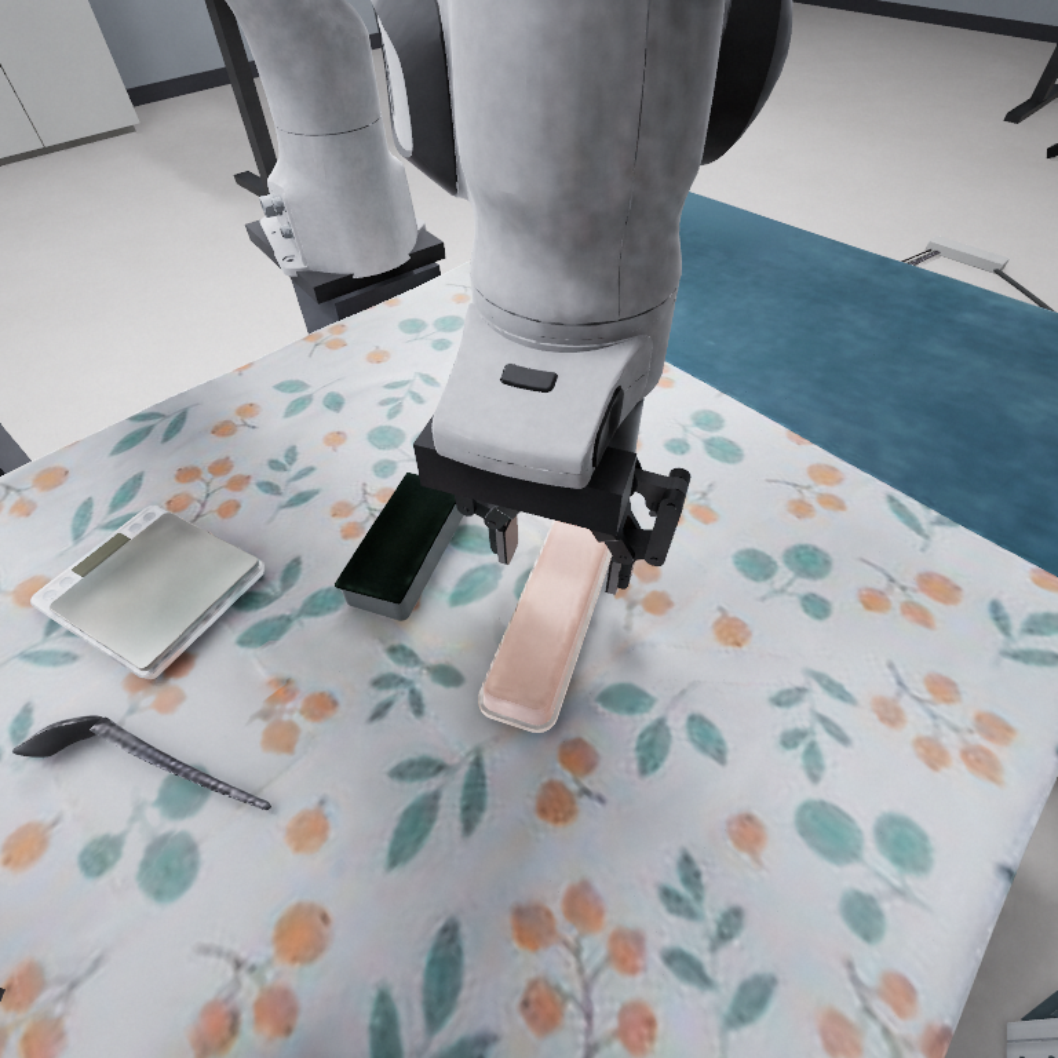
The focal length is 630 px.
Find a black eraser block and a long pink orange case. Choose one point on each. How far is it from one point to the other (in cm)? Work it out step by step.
Black eraser block: pixel (390, 579), depth ≈ 42.2 cm
Long pink orange case: pixel (535, 630), depth ≈ 40.1 cm
Difference in the image plane ≈ 10.1 cm
Depth difference = 42.2 - 40.1 = 2.1 cm
Straight-line distance = √(difference in the image plane² + depth difference²) = √(10.1² + 2.1²) = 10.3 cm
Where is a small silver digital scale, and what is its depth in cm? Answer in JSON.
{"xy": [105, 598], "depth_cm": 42.8}
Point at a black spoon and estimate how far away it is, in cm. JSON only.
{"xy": [53, 743], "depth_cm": 37.3}
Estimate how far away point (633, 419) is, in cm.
29.8
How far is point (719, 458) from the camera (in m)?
0.53
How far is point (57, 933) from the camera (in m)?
0.32
